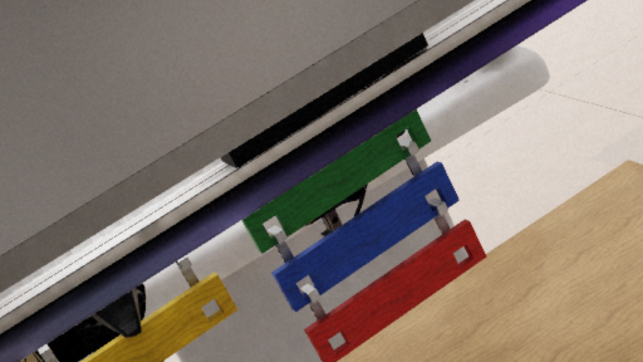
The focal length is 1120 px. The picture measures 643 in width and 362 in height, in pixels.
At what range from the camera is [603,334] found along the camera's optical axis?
99.5 centimetres

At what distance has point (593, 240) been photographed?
1134mm

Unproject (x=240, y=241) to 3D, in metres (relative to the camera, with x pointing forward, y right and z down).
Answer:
(1.263, -0.092, 0.069)

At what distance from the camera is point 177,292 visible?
1.247 meters

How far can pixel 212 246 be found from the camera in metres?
1.263

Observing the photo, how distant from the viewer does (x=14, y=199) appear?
2.180ft

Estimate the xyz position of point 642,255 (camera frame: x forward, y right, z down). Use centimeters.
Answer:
(107.4, 30.2, 7.1)

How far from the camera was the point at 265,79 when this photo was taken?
2.313 ft

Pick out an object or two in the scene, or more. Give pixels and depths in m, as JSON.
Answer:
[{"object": "red slat", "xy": [438, 268], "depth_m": 0.901}, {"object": "blue slat", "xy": [351, 257], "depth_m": 0.868}, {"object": "yellow slat", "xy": [182, 326], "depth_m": 0.865}]

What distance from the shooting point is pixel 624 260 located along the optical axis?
3.542 feet

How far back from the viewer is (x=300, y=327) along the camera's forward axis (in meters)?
1.471
